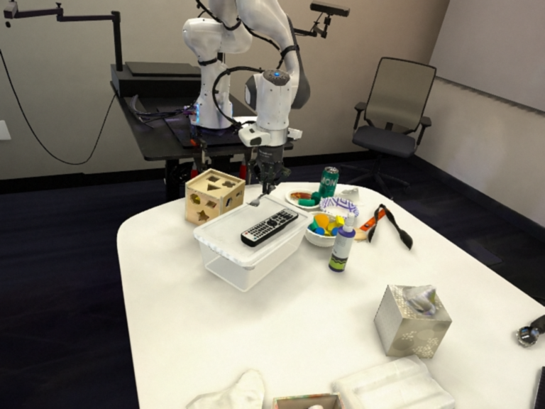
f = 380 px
Measured in 3D, the distance from the gray tissue box seen at (419, 314) to the flat black box seen at (154, 68) is 173.3 centimeters.
The camera depth at the crumpled paper tissue seen at (351, 196) is 155.7 centimeters.
Looking through the camera, the wooden shape sorter box seen at (203, 187) is about 119.7 centimeters away.
The z-distance from the camera to the clear plastic storage box seen at (242, 278) is 97.1 centimeters.
The segment joining the clear plastic storage box seen at (242, 278) and the surface at (238, 237) has a length of 11.0 centimeters.
In this photo, of the gray tissue box seen at (419, 314) and the spray bottle seen at (345, 233), the one closer to the camera is the gray tissue box.
In this photo, of the surface at (187, 374) and the flat black box seen at (154, 68), the one closer to the camera is the surface at (187, 374).
Depth-wise, of the surface at (68, 380) and the surface at (238, 237), the nearer is the surface at (238, 237).
